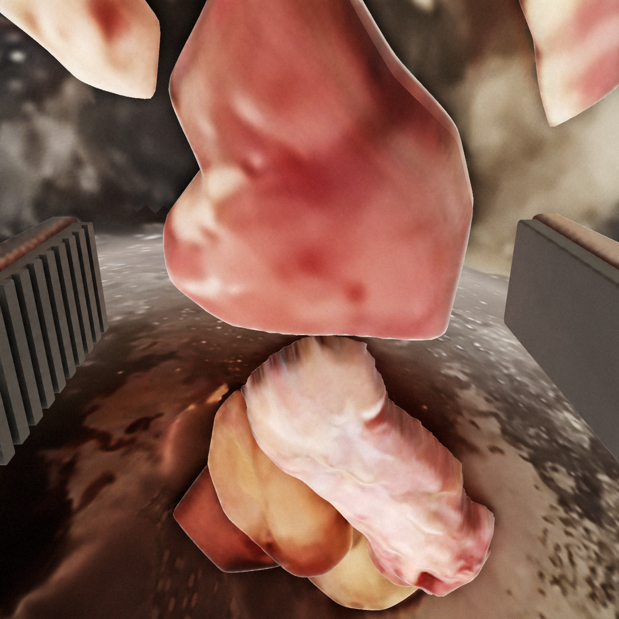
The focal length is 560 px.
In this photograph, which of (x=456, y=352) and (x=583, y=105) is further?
(x=456, y=352)

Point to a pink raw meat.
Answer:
[310, 419]

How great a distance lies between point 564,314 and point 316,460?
0.794ft

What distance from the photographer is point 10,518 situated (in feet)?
1.08

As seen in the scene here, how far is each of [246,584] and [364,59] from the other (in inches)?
15.95

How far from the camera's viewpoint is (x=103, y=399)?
0.33 meters

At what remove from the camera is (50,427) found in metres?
0.32

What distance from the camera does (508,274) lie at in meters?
0.14

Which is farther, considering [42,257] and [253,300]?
[253,300]

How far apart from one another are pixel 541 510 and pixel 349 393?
133 mm

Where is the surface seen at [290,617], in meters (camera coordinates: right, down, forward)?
(-0.014, 0.226, 0.412)

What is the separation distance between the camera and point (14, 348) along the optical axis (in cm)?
7.1

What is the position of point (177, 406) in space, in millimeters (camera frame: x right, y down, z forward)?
(-85, 63, 364)

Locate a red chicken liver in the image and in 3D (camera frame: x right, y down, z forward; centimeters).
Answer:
[335, 144], at (0.5, -3.0, 10.3)

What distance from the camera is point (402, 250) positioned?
11.4cm

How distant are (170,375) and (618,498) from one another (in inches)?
9.69

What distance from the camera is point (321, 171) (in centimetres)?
10.5

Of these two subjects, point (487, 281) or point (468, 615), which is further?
point (468, 615)

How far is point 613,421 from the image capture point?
2.73 inches
